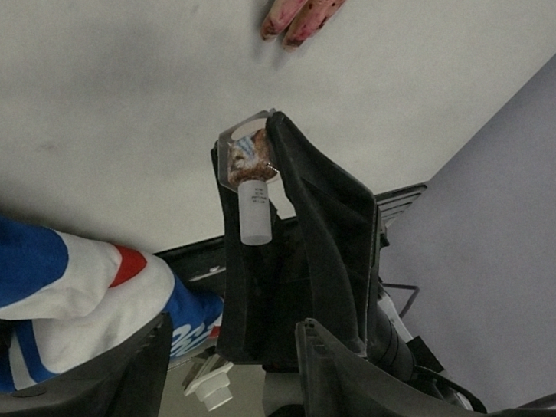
Does the end effector need a leftward or rightward shift to align with point (77, 6)?
(1) left
(2) right
-> (1)
Determine whether point (274, 13) is positioned to the right of the gripper in the frame.
(1) Yes
(2) No
-> (1)
teleop check: sideways distance from claw to the clear container, in cm?
-> 0.6 cm right.
Are my finger tips less than 15 cm off from the white cylinder located at (250, 205)?
(1) No
(2) Yes
-> (2)
the depth at the clear container?
(1) 34.6 cm
(2) 18.5 cm
-> (2)
